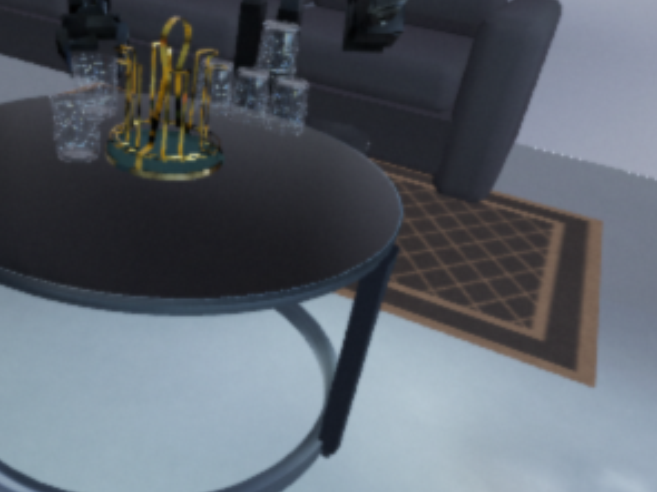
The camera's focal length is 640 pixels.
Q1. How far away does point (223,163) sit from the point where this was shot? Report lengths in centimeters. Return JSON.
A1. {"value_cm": 107.0}

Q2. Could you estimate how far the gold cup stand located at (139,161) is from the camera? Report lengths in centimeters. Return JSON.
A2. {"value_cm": 96.9}

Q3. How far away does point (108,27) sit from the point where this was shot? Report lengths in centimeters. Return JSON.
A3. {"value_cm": 108.1}

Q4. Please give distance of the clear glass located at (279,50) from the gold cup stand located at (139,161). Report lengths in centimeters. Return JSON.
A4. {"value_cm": 37.5}

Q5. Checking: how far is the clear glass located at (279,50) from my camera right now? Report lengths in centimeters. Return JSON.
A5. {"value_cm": 118.9}

